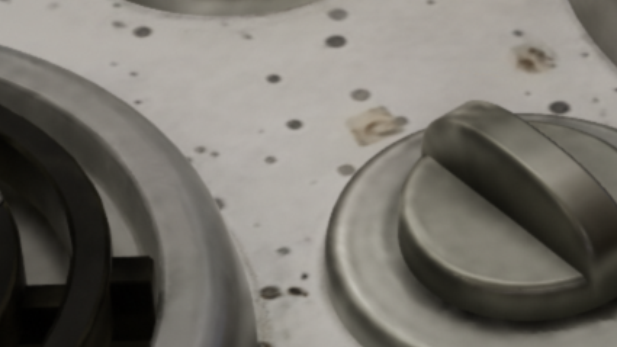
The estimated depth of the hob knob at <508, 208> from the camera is 11.6 inches.
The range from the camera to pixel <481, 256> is 11.4 inches.
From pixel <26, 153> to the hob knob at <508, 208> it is 2.5 inches.
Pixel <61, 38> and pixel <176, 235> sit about 2.6 inches from each other.
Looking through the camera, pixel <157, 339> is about 11.0 inches away.
